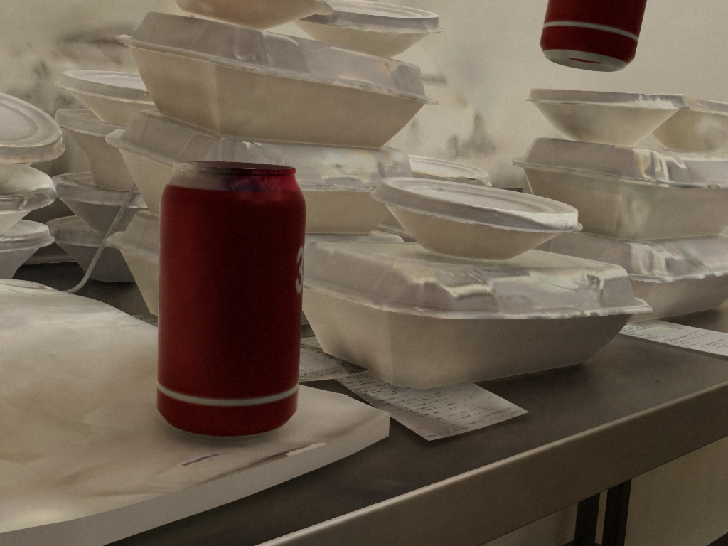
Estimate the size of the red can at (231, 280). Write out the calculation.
Real size ≈ 12.2 cm
Opposite edges: (229, 441), (233, 162)
Size in pixels = √((233 − 229)² + (441 − 162)²) = 279 px
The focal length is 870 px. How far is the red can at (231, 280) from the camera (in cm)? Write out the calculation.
Distance = focal length × real size / size in pixels = 870 × 12.2 / 279 = 38.0 cm
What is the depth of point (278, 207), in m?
0.373
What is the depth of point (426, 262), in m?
0.500
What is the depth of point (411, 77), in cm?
66.8
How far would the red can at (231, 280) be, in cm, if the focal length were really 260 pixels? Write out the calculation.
Distance = focal length × real size / size in pixels = 260 × 12.2 / 279 = 11.4 cm
